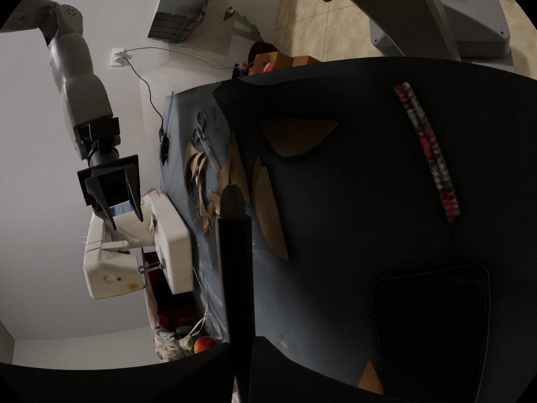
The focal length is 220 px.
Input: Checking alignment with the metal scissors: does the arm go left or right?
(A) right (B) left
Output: B
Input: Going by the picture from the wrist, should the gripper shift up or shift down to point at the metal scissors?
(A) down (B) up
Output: B
